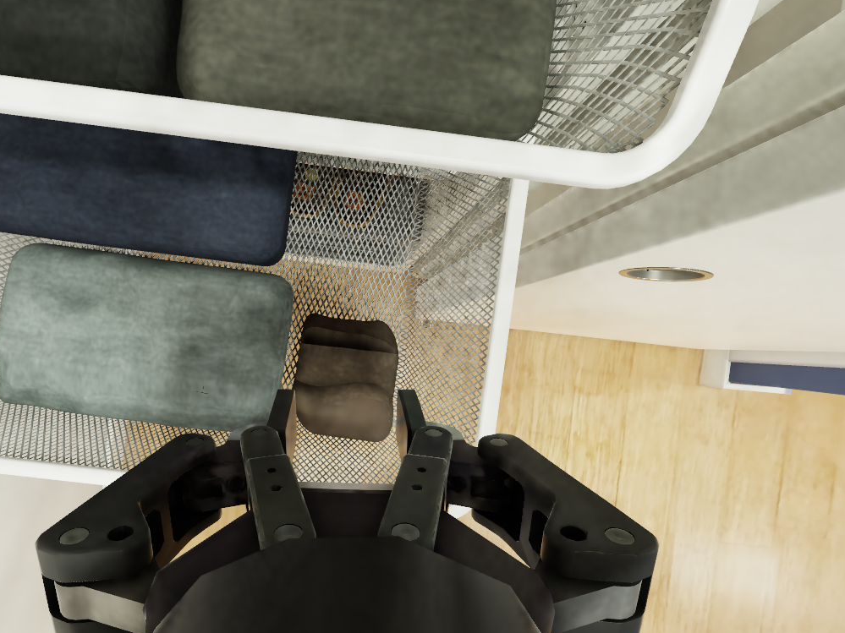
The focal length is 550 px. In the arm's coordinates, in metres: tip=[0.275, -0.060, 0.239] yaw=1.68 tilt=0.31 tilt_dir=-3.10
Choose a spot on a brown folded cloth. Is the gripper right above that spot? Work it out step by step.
Brown folded cloth: pixel (345, 352)
Where the gripper would land: (340, 376)
Offset right in the image ≈ 0.005 m
Offset up in the image ≈ 0.020 m
Image right, in the arm's axes = (cos(yaw), sin(yaw)) = (cos(1.68), sin(1.68)) = (-0.109, 0.994)
Image up, in the arm's axes = (-sin(yaw), cos(yaw)) = (-0.994, -0.109)
Move = offset right × image right + offset up × image up = 0.005 × (-0.109, 0.994) + 0.020 × (-0.994, -0.109) = (-0.020, 0.003) m
Goal = tip + move = (0.275, -0.060) + (-0.020, 0.003) = (0.255, -0.057) m
Length of the move = √((-0.020)² + 0.003²) = 0.02022 m
Lined up (within 0.02 m)? 0.02022 ≥ 0.02, so no
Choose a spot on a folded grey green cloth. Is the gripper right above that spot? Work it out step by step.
Folded grey green cloth: pixel (104, 356)
Where the gripper would land: (340, 376)
Offset right in the image ≈ -0.188 m
Offset up in the image ≈ 0.019 m
Image right, in the arm's axes = (cos(yaw), sin(yaw)) = (cos(1.68), sin(1.68)) = (-0.109, 0.994)
Image up, in the arm's axes = (-sin(yaw), cos(yaw)) = (-0.994, -0.109)
Move = offset right × image right + offset up × image up = -0.188 × (-0.109, 0.994) + 0.019 × (-0.994, -0.109) = (0.002, -0.189) m
Goal = tip + move = (0.275, -0.060) + (0.002, -0.189) = (0.277, -0.249) m
Length of the move = √(0.002² + (-0.189)²) = 0.189 m
Lined up (within 0.02 m)? 0.189 ≥ 0.02, so no
